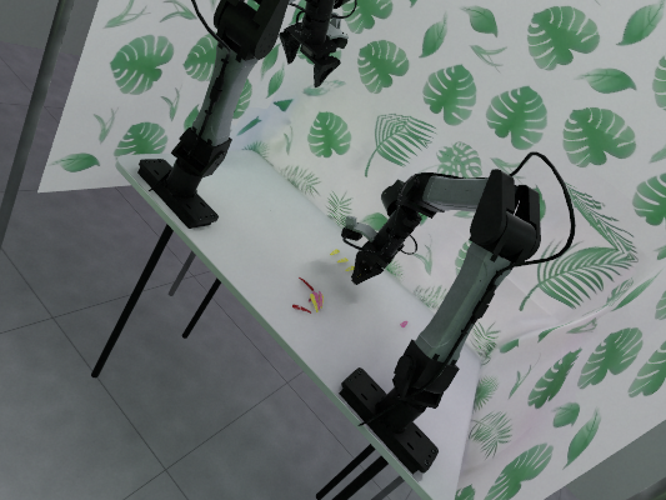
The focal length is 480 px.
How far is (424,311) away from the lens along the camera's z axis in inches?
49.98

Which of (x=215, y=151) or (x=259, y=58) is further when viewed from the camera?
(x=215, y=151)

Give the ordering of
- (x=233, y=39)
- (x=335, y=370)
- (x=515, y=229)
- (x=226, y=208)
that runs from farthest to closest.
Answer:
(x=226, y=208)
(x=335, y=370)
(x=233, y=39)
(x=515, y=229)

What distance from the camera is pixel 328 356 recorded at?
0.91 meters

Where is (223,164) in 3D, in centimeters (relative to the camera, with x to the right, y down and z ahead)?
(-29.1, -22.6, 125.9)

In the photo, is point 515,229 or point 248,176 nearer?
point 515,229

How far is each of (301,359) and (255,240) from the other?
0.32 m

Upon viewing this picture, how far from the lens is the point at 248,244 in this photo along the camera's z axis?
3.425ft

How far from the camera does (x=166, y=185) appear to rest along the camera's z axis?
3.195ft

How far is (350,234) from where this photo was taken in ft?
3.43

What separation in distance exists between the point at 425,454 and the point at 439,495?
6.8 cm

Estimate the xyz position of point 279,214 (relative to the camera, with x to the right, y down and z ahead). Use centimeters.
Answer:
(-13.8, -9.1, 122.6)

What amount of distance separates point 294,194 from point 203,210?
414 mm

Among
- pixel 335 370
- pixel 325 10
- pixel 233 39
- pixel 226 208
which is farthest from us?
pixel 226 208

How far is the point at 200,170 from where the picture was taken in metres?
0.96

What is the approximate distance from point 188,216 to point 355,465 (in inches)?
37.02

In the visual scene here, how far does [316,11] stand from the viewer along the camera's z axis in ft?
3.18

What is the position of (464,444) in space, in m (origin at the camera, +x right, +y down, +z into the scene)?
(0.258, 0.382, 0.944)

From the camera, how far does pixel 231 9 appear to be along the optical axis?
77.6 centimetres

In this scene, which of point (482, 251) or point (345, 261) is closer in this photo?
point (482, 251)

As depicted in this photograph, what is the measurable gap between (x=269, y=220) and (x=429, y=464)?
652 millimetres

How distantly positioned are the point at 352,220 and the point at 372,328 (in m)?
0.25

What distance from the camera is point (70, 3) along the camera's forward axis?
796 mm
